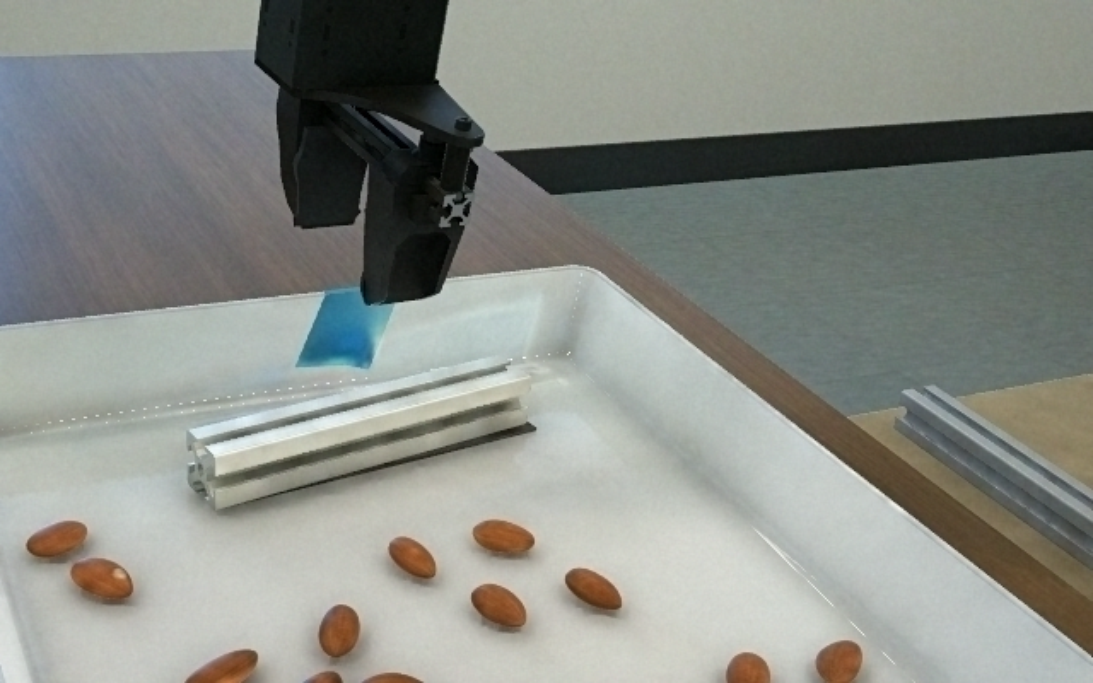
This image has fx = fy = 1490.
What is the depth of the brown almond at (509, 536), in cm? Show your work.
True size ≈ 1.9 cm
Edge pixels: (473, 536), (534, 536)
Size in pixels = 534 - 473 = 61 px
Distance from the camera = focal length × true size / size in pixels = 1490 × 1.9 / 61 = 46.4 cm
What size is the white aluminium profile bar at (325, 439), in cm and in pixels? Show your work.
True size ≈ 12.2 cm
Edge pixels: (187, 473), (529, 390)
Size in pixels = √((529 - 187)² + (473 - 390)²) = 352 px
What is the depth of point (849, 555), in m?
0.448
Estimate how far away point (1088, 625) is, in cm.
45.3
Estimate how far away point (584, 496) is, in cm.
49.0
